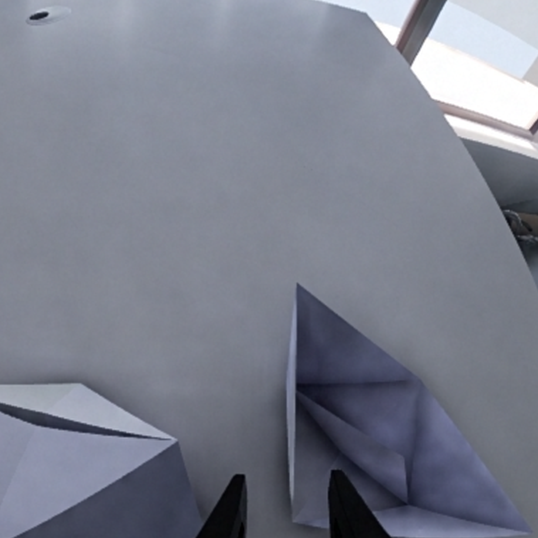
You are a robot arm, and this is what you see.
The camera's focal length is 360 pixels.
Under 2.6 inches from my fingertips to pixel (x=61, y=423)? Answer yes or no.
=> no
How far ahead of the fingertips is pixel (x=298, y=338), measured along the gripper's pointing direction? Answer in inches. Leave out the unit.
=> 2.8
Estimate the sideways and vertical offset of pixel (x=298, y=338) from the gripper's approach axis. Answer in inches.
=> right: 0.2 / up: 0.5
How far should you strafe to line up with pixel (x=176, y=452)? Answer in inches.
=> left: 1.5
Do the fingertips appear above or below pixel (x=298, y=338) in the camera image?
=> below
